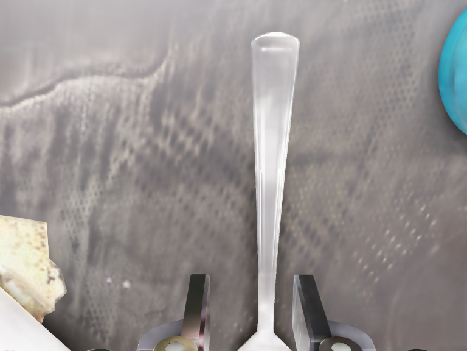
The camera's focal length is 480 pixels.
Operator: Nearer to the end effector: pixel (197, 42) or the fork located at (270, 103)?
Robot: fork located at (270, 103)
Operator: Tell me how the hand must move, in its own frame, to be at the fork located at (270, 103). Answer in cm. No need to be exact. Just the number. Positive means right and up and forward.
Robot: [1, 7, 3]
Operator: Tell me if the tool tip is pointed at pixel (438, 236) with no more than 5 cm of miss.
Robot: nope
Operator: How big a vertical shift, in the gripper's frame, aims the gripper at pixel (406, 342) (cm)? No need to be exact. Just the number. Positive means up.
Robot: -4
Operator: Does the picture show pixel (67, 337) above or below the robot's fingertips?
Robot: below
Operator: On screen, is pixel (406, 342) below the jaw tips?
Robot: yep
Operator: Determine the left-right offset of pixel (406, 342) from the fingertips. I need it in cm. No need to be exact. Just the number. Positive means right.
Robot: 7
